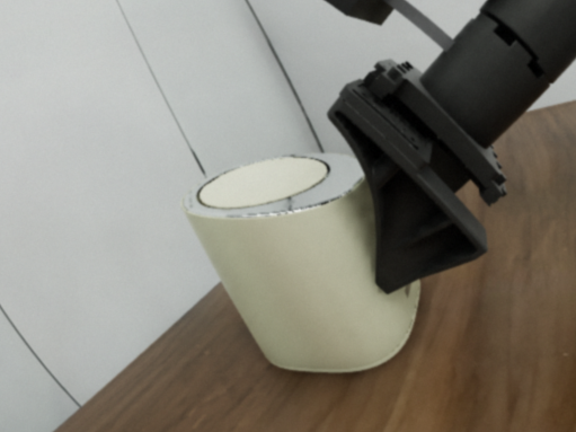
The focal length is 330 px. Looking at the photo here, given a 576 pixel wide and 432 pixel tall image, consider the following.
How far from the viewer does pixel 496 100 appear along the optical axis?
136 mm

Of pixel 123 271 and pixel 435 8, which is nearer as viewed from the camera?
pixel 123 271

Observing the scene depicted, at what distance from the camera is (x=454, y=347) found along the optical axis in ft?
0.637

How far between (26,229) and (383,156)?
0.446 metres

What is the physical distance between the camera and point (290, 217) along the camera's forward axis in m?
0.191

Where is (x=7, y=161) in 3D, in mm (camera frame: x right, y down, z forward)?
(-381, -75, 336)

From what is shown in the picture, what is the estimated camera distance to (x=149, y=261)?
0.480m

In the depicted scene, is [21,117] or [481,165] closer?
[481,165]

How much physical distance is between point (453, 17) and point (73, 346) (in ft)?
2.901

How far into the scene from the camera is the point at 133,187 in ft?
1.559

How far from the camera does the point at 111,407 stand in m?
0.279

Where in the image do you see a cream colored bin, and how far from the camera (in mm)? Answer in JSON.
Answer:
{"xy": [288, 257], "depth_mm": 198}

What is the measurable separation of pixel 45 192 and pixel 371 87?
0.439 meters

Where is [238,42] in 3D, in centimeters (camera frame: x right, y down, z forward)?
(-11.1, -40.6, 70.1)

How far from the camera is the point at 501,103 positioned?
13.6cm

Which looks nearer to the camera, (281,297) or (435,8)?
(281,297)

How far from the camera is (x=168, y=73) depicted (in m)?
0.539

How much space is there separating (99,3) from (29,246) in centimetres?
43.2
